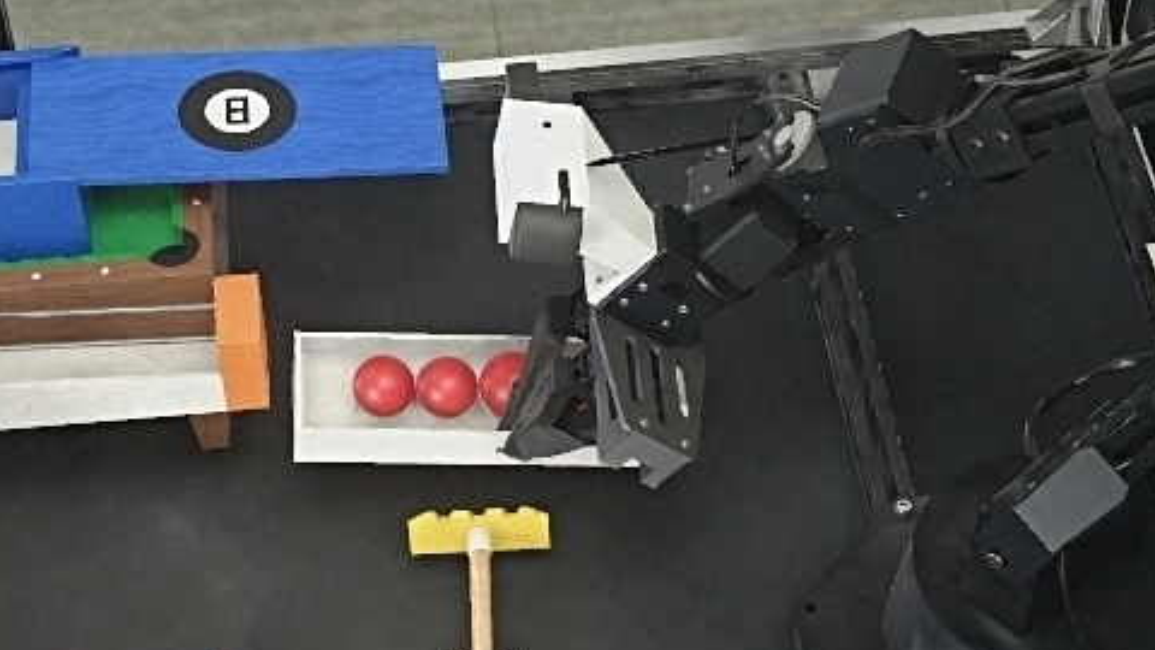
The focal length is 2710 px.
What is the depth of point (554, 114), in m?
1.138
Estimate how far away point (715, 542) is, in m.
1.312
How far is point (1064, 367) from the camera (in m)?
1.374
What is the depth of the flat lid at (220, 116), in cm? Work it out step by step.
True size ≈ 19.3 cm
Edges: (31, 122), (442, 109)
Size in the image = √((442 − 31)² + (122 − 109)²) = 411 px
Distance = focal length × true size ÷ size in the image = 2710 × 19.3 ÷ 411 = 127.3 cm
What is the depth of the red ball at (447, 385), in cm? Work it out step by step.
True size ≈ 2.9 cm
Edges: (447, 356), (447, 418)
Size in the image = 418 − 356 = 62 px
Distance = focal length × true size ÷ size in the image = 2710 × 2.9 ÷ 62 = 126.8 cm
